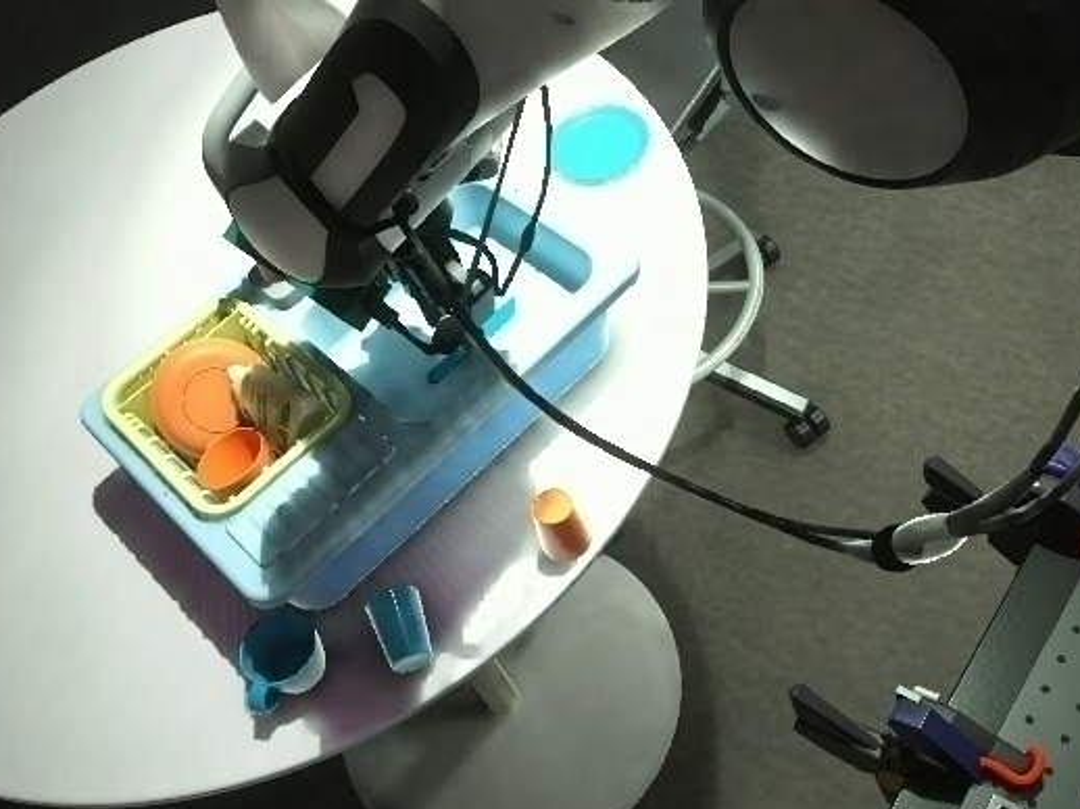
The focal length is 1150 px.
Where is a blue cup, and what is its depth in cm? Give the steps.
Location: (397, 624)
Opposite edges: (387, 590), (418, 667)
Span in the image = sqrt((418 - 387)^2 + (667 - 590)^2) = 83 px
True span ≈ 6.2 cm
Depth = focal length * true span / span in the image = 1150 * 6.2 / 83 = 85.9 cm
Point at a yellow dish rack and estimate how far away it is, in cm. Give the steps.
Location: (128, 382)
Opposite edges: (156, 468), (291, 340)
Span in the image = sqrt((291 - 156)^2 + (468 - 340)^2) = 186 px
True span ≈ 14.1 cm
Depth = focal length * true span / span in the image = 1150 * 14.1 / 186 = 87.2 cm
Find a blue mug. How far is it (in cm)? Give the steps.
Location: (265, 655)
Opposite edges: (248, 677), (316, 633)
Span in the image = sqrt((316 - 248)^2 + (677 - 633)^2) = 81 px
True span ≈ 5.9 cm
Depth = focal length * true span / span in the image = 1150 * 5.9 / 81 = 83.8 cm
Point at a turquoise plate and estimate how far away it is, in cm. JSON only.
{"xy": [609, 146], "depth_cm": 108.3}
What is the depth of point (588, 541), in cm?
87.5
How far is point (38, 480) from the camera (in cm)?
101.1
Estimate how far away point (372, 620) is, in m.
0.851
